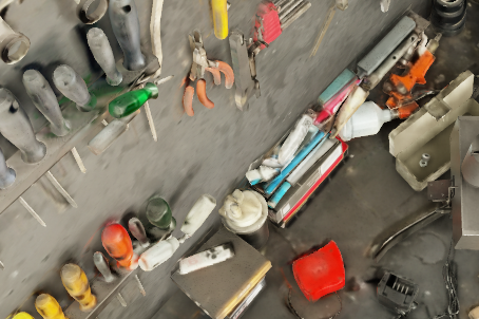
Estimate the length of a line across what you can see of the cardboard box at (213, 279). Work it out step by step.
Actual span ≈ 10.9 cm
Opposite edges: (194, 300), (247, 243)
Apparent span = √((247 - 194)² + (300 - 243)²) = 78 px
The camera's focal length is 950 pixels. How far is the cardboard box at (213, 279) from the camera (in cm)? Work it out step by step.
Distance from the camera = focal length × actual span / apparent span = 950 × 10.9 / 78 = 132.8 cm
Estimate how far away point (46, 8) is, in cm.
84.7
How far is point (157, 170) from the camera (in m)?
1.17
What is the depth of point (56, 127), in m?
0.91
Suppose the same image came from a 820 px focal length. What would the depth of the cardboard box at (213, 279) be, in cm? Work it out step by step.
Distance from the camera = focal length × actual span / apparent span = 820 × 10.9 / 78 = 114.6 cm
